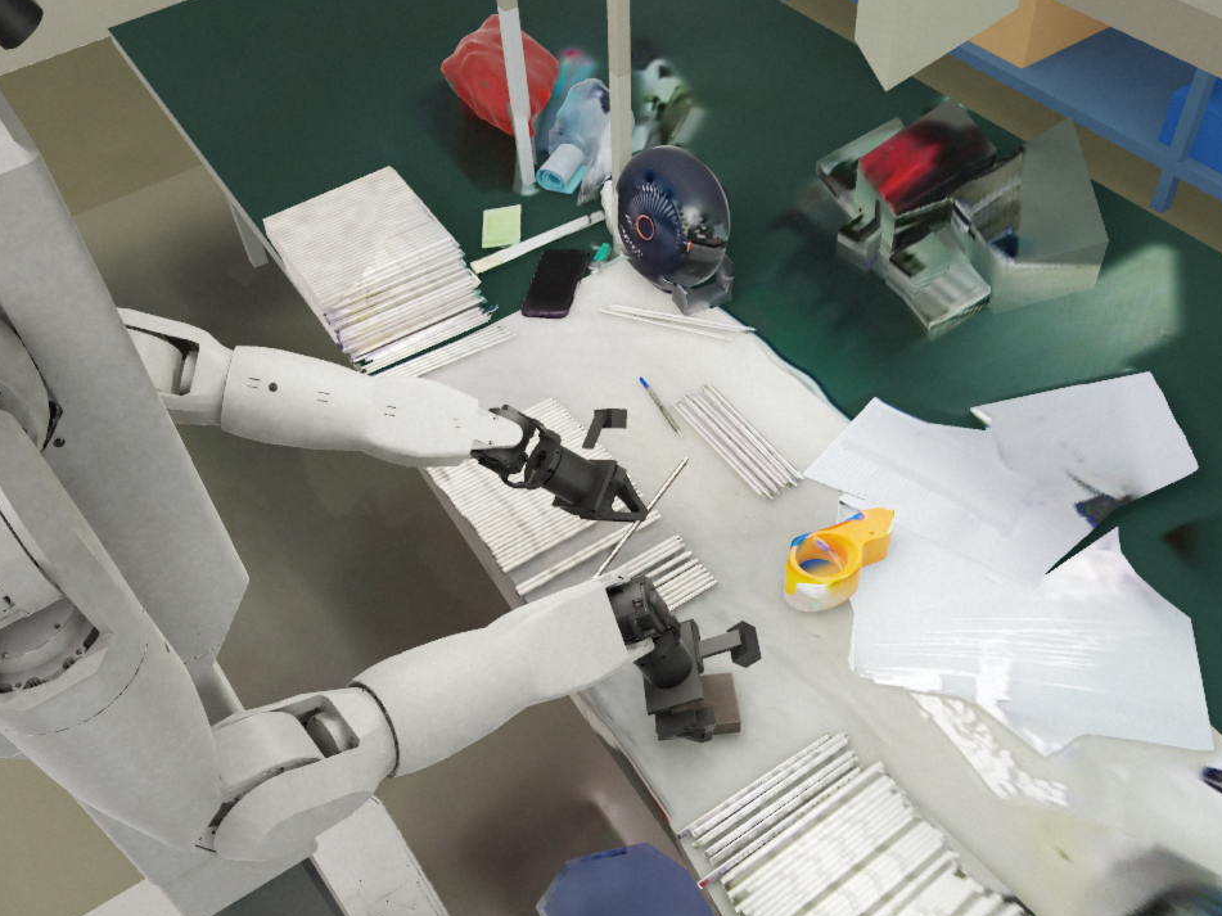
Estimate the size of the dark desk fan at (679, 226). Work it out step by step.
Real size ≈ 21.6 cm
Edges: (622, 169), (719, 266)
Apparent size = √((719 − 622)² + (266 − 169)²) = 137 px
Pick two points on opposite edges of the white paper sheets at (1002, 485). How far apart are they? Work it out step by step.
Real size ≈ 43.2 cm
Edges: (865, 498), (1197, 467)
Apparent size = √((1197 − 865)² + (498 − 467)²) = 333 px
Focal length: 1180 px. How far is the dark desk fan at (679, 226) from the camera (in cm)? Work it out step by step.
Depth = focal length × real size ÷ apparent size = 1180 × 21.6 ÷ 137 = 186.0 cm
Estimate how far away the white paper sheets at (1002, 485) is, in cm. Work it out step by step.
Depth = focal length × real size ÷ apparent size = 1180 × 43.2 ÷ 333 = 153.1 cm
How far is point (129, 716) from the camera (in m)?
0.754
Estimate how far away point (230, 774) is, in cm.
93.7
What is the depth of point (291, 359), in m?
1.312
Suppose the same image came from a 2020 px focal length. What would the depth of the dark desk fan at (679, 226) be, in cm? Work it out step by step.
Depth = focal length × real size ÷ apparent size = 2020 × 21.6 ÷ 137 = 318.5 cm
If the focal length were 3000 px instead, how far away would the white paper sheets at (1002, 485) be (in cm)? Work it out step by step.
Depth = focal length × real size ÷ apparent size = 3000 × 43.2 ÷ 333 = 389.2 cm
